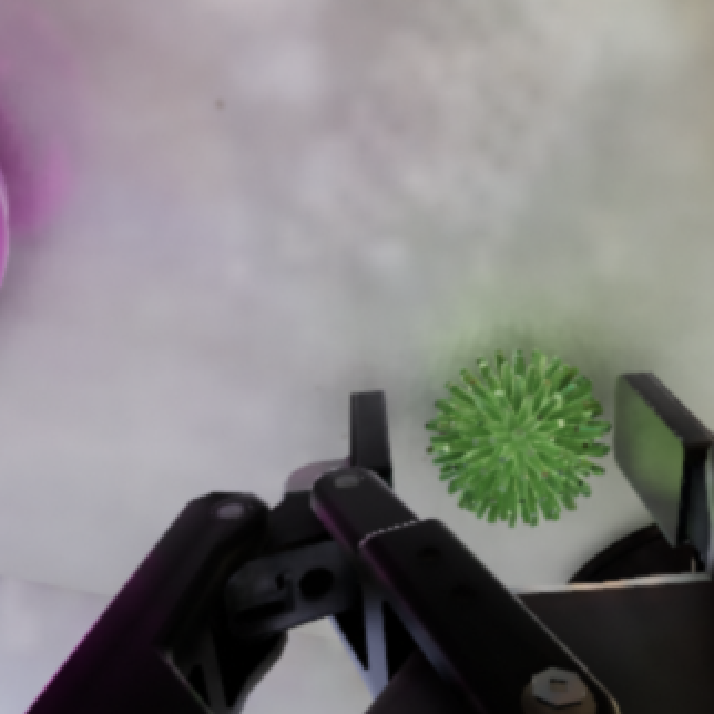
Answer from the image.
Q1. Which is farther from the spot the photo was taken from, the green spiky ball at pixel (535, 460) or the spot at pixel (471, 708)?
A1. The green spiky ball at pixel (535, 460)

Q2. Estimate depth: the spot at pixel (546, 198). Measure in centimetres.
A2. About 15.7 centimetres

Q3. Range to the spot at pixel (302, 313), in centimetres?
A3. About 17.1 centimetres

